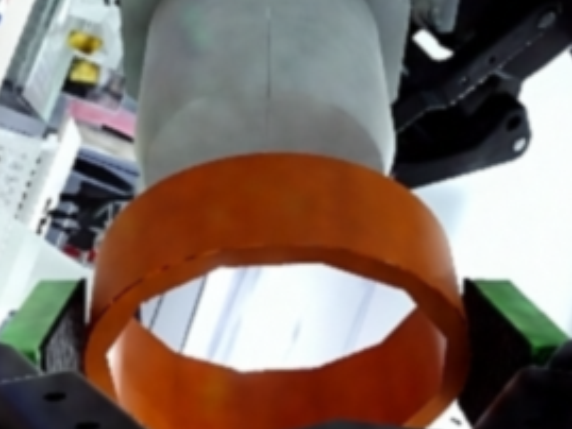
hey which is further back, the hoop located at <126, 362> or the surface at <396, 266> hoop located at <126, 362>
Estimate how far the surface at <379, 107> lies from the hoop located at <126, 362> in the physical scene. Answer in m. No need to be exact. 0.07
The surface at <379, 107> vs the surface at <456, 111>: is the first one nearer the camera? Yes.
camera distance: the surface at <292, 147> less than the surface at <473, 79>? Yes.
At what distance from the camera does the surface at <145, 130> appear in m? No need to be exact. 0.19
